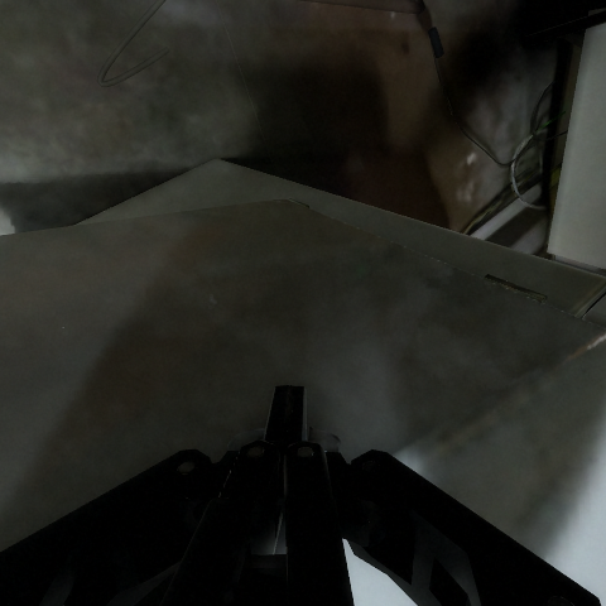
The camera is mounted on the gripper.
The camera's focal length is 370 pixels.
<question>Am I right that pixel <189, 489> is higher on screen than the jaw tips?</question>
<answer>nope</answer>
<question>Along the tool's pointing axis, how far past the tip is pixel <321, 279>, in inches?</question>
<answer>about 5.6 inches</answer>
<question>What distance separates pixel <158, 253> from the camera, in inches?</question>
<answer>about 13.0 inches</answer>
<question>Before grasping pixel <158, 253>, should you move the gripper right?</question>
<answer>nope</answer>
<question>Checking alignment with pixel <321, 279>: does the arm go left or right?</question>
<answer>right</answer>
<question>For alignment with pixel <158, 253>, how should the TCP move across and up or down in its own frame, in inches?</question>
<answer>5.1 inches to the left; 1.3 inches up</answer>
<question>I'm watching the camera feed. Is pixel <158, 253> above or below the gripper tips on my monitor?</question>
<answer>above</answer>
